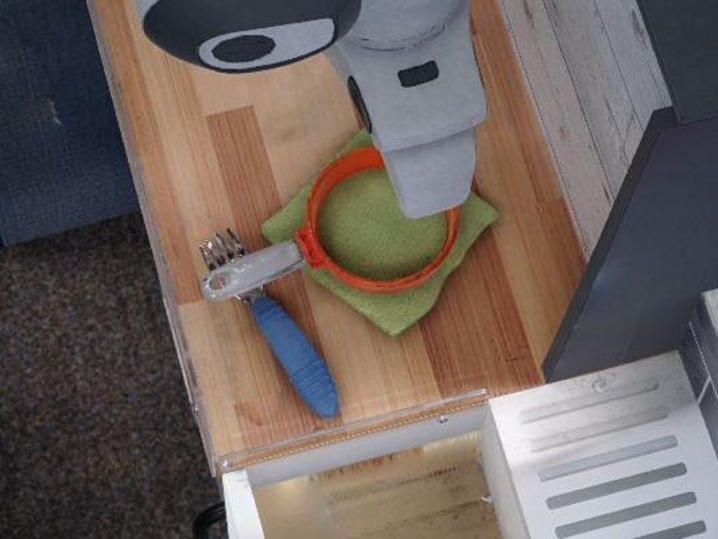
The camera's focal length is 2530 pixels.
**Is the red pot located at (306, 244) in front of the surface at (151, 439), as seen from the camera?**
Yep

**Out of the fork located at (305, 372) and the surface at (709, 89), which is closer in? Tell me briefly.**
The surface at (709, 89) is closest.

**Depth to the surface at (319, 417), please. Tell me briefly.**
Its depth is about 4.9 feet.

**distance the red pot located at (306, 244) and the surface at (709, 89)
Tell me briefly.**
My estimate is 1.2 feet.

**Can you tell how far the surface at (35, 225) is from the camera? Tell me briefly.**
Somewhere near 6.8 feet.

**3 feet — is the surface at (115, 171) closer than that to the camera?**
Nope

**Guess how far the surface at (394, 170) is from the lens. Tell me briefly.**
4.5 feet or so.

